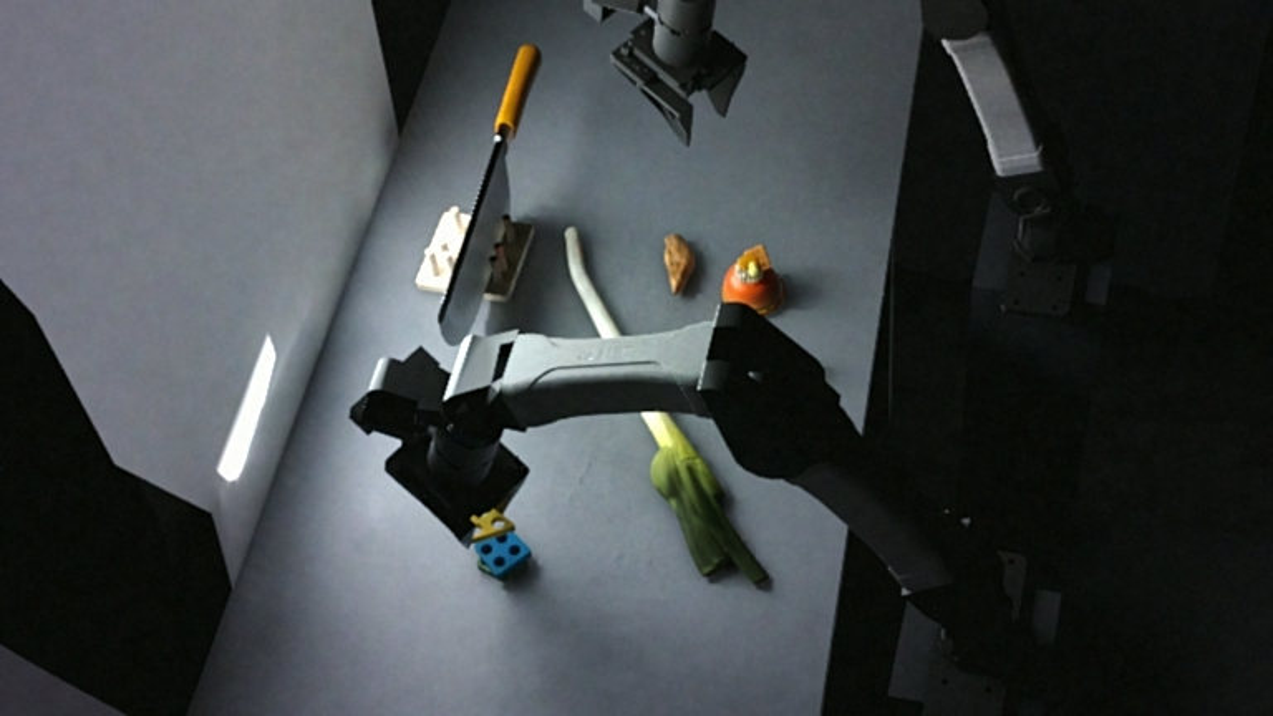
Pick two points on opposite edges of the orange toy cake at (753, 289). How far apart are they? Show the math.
Actual span: about 6.8 cm
Edges: (737, 262), (768, 314)
Span in the image = sqrt((768 - 737)^2 + (314 - 262)^2) = 61 px
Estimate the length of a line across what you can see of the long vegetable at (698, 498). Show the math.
Actual span: about 5.3 cm
Edges: (674, 512), (721, 487)
Span in the image = sqrt((721 - 674)^2 + (512 - 487)^2) = 53 px
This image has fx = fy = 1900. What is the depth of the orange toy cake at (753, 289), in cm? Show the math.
Distance from the camera = focal length * actual span / span in the image = 1900 * 6.8 / 61 = 211.8 cm
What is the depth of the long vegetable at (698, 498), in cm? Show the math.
Distance from the camera = focal length * actual span / span in the image = 1900 * 5.3 / 53 = 190.0 cm
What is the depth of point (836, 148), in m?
2.17
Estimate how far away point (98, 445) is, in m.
2.97
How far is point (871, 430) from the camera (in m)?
2.84
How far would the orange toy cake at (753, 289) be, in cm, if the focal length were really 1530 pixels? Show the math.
Distance from the camera = focal length * actual span / span in the image = 1530 * 6.8 / 61 = 170.6 cm
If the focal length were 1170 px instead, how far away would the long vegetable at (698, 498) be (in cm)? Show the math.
Distance from the camera = focal length * actual span / span in the image = 1170 * 5.3 / 53 = 117.0 cm
